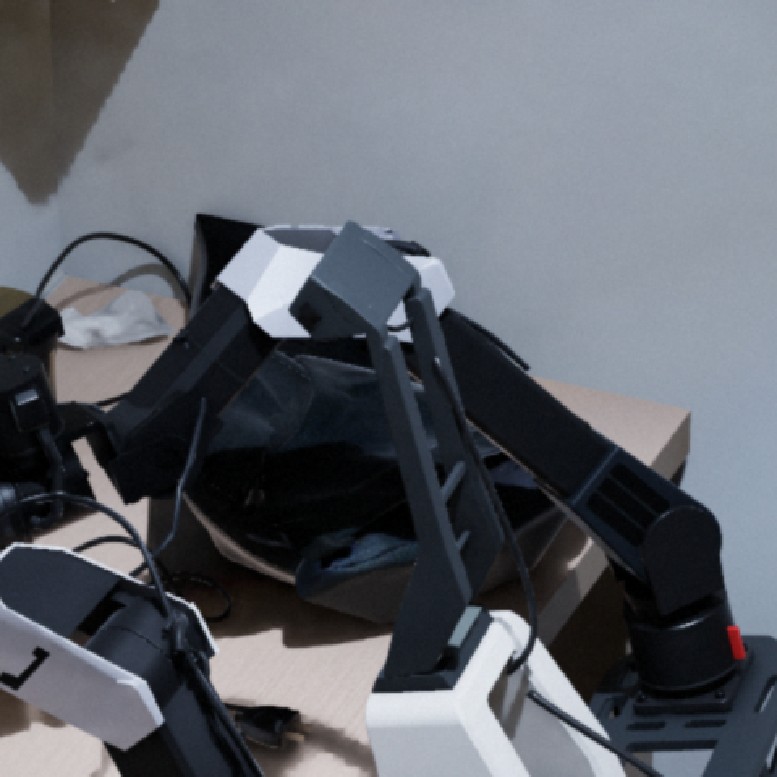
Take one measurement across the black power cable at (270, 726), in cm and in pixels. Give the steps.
Real size ≈ 5.1 cm
Edge pixels: (238, 725), (310, 729)
Size in pixels = √((310 − 238)² + (729 − 725)²) = 72 px
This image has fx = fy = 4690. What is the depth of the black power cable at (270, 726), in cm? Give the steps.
Depth = focal length × real size / size in pixels = 4690 × 5.1 / 72 = 332.2 cm
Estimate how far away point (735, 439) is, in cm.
371.3
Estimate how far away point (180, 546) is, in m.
3.556
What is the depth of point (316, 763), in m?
3.308
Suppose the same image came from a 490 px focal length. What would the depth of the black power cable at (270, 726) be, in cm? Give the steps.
Depth = focal length × real size / size in pixels = 490 × 5.1 / 72 = 34.7 cm
